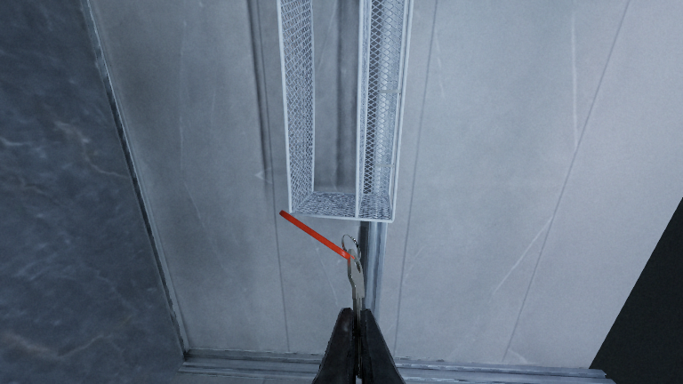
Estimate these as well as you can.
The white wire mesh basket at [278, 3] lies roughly 262 mm from the fingertips.
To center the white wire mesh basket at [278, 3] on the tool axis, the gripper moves 73 mm left and 183 mm up.
